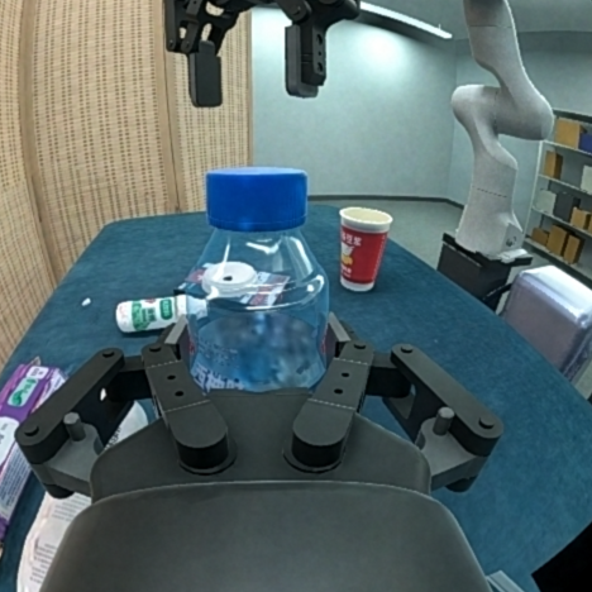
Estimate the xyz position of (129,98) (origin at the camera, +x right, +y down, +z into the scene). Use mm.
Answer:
(-519, -640, 706)

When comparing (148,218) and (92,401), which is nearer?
(92,401)

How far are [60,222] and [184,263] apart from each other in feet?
2.246

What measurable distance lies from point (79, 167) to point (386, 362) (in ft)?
3.495

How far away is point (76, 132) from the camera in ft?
2.207

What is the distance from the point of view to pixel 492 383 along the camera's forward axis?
29.2 cm

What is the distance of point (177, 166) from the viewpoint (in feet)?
2.979

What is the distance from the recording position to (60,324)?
332 mm

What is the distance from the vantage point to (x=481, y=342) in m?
0.359

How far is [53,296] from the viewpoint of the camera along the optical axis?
1.280ft

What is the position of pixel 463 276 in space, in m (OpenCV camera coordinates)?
(0.402, -0.041, 0.640)

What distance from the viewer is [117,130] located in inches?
29.22

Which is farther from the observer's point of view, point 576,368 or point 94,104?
point 94,104

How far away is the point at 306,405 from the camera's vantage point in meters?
0.070

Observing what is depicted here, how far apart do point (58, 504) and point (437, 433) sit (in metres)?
0.194

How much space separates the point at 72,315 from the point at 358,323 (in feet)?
1.347

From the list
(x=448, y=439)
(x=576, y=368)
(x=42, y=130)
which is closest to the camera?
(x=448, y=439)
